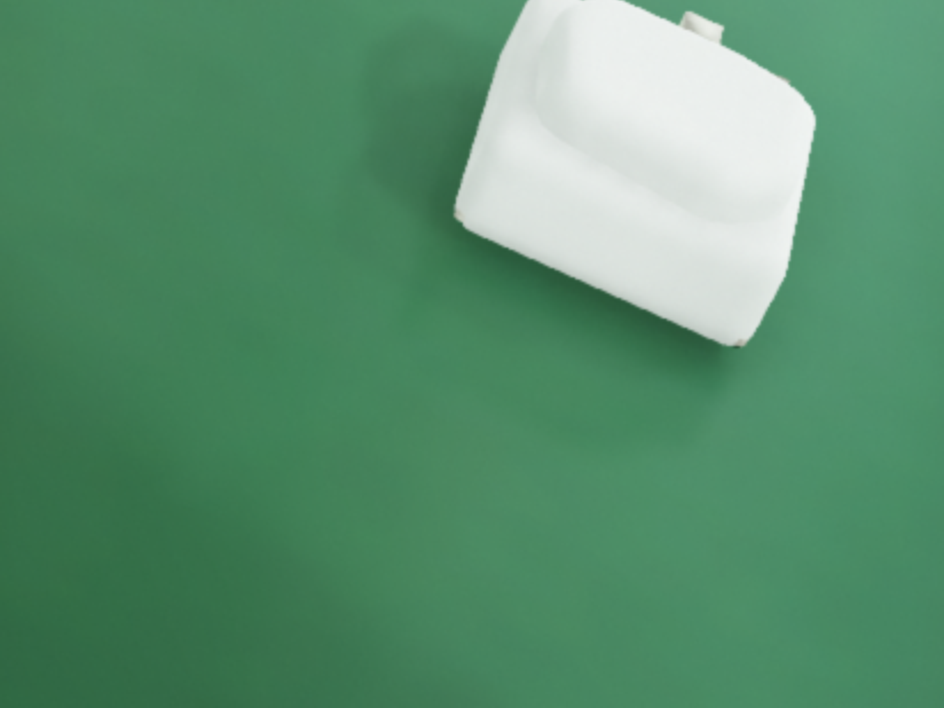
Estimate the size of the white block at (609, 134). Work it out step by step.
True size ~ 4.0 cm
Edges: (492, 82), (796, 218)
Apparent size = sqrt((796 - 492)**2 + (218 - 82)**2) = 333 px
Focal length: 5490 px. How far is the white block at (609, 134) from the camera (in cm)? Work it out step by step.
Distance = focal length * true size / apparent size = 5490 * 4.0 / 333 = 65.9 cm
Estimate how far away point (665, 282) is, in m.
0.649
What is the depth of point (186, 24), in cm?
66.4
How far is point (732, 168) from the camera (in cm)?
64.6
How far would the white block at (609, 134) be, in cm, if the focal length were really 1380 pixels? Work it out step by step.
Distance = focal length * true size / apparent size = 1380 * 4.0 / 333 = 16.6 cm
